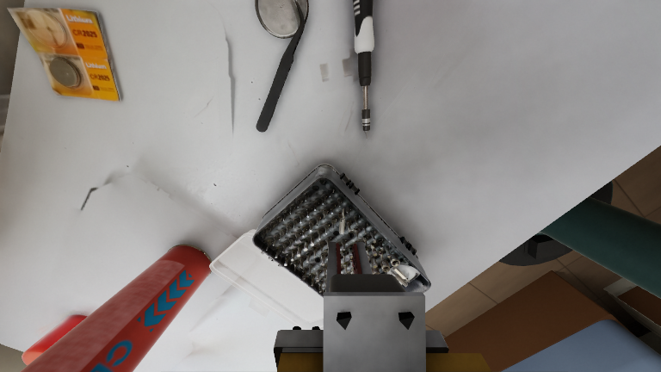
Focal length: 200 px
- Is it the coin battery at <60, 70> or point <656, 172> that's farther from the camera?
- point <656, 172>
- Is it point <81, 190> or the orange battery blister card at <59, 24> that's farther from the camera?
- point <81, 190>
- Is it point <544, 40> or point <200, 238> that's farther from the camera?
- point <200, 238>
- what depth is point <575, 86> at
- 0.171 m
- Is the gap between the camera and point <262, 148> smaller than 0.5 m?
- yes
